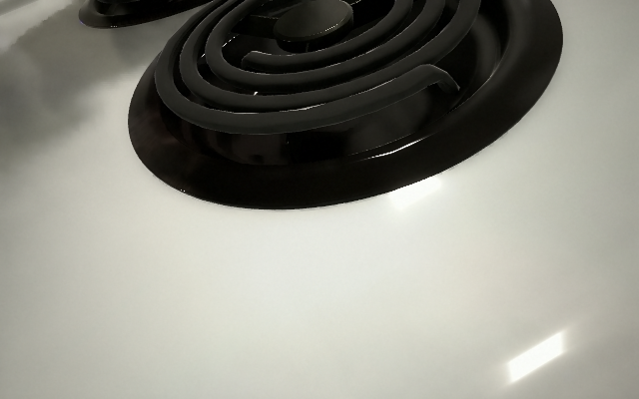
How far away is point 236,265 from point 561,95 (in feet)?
0.361

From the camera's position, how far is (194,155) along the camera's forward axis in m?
0.098

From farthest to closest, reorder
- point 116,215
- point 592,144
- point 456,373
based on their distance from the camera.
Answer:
point 116,215 → point 592,144 → point 456,373

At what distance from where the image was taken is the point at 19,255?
9.2 cm

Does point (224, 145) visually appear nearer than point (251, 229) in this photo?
No

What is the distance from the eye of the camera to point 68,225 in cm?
9.6

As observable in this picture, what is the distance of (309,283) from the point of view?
6.6 cm

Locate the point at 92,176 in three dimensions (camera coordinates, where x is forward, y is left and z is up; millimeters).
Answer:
(109, 93, 10)

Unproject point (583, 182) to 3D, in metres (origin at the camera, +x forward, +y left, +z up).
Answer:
(0.066, -0.065, 0.004)

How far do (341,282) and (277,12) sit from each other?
19.4 centimetres

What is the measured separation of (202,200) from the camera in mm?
89

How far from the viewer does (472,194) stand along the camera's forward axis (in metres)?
0.070

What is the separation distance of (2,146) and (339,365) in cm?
19.9

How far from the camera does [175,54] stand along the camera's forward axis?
13.2 centimetres

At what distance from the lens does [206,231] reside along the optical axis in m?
0.082

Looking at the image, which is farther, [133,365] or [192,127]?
[192,127]

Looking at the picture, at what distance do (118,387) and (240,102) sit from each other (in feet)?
0.283

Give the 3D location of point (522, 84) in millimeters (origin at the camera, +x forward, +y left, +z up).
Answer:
(84, -64, 36)

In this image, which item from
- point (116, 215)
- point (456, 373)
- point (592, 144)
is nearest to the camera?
point (456, 373)

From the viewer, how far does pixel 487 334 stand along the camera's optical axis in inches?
2.09

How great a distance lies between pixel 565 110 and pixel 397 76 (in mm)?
50

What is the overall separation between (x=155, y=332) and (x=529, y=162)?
108mm

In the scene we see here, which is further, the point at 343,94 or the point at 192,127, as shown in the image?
the point at 192,127
